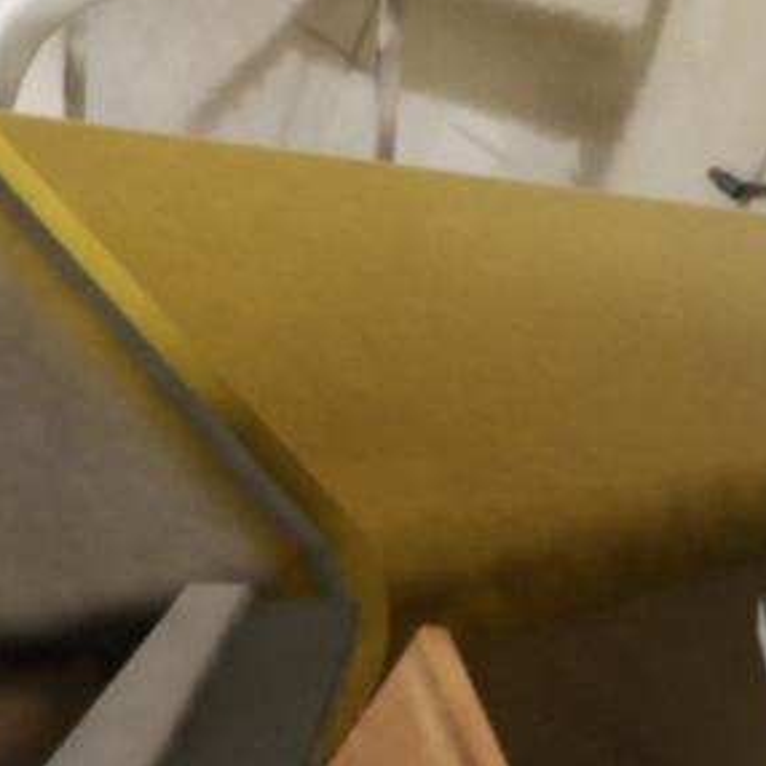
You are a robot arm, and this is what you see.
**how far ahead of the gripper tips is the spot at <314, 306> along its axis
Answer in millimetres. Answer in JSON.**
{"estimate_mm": 194}

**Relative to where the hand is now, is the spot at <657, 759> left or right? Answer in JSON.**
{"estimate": "right"}

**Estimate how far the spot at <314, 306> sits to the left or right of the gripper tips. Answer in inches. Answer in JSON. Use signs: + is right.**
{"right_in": -2.0}

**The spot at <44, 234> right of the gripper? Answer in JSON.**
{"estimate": false}

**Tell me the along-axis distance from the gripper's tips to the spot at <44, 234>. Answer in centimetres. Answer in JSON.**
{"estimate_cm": 18.4}

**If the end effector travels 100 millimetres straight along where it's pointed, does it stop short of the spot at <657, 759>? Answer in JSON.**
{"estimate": true}

